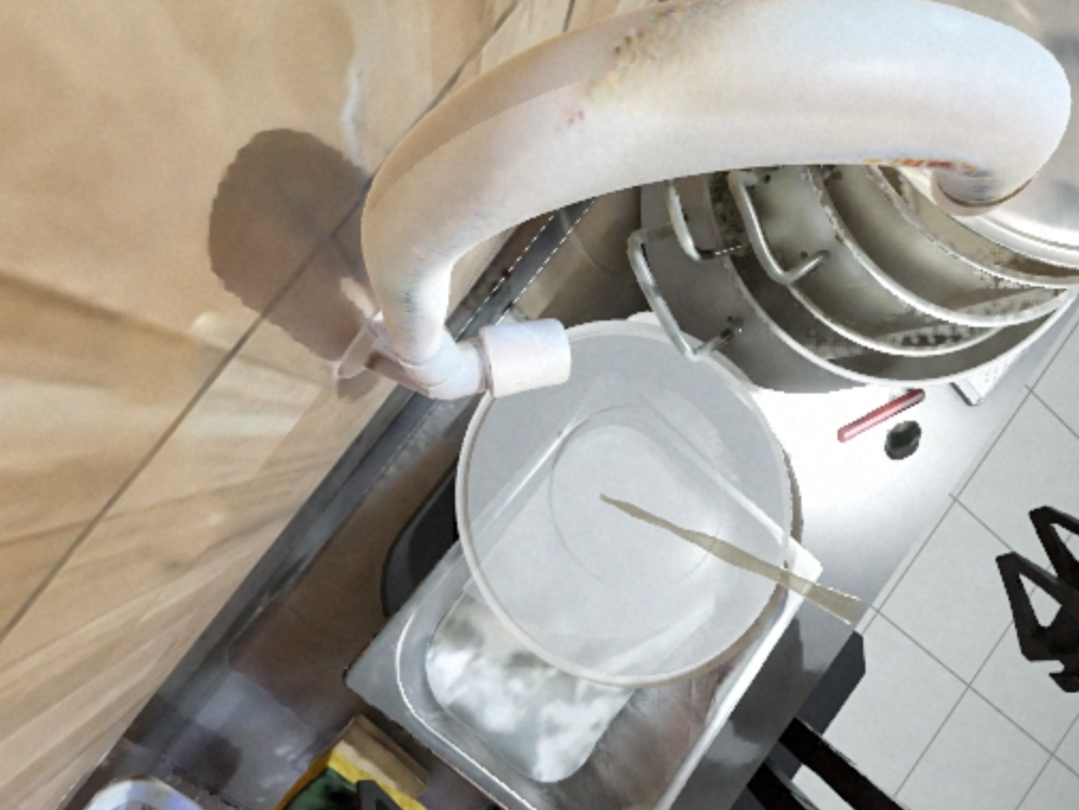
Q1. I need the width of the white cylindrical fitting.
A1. Roughly 4.4 cm.

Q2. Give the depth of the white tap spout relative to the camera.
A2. Roughly 7.4 cm.

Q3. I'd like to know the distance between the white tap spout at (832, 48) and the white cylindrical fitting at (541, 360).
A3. Roughly 21.4 cm.

